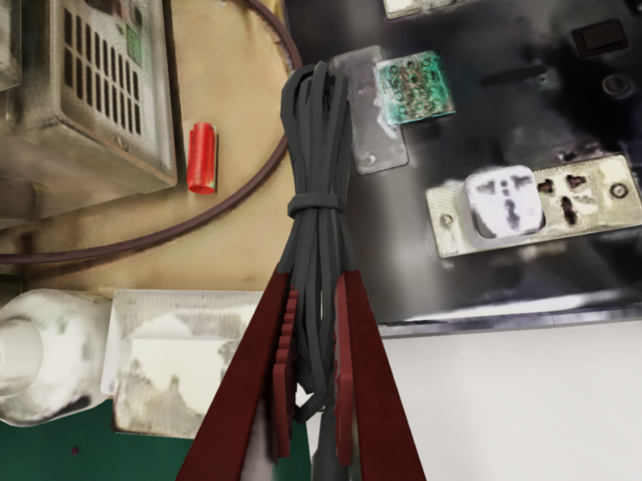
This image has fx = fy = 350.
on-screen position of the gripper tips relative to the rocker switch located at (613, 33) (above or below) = below
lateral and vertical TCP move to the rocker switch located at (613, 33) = 7.7in to the right / 3.8in up
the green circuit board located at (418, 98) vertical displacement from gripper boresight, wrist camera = 2.2in up
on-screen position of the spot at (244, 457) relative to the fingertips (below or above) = below
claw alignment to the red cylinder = 3.3in to the left / 0.3in up
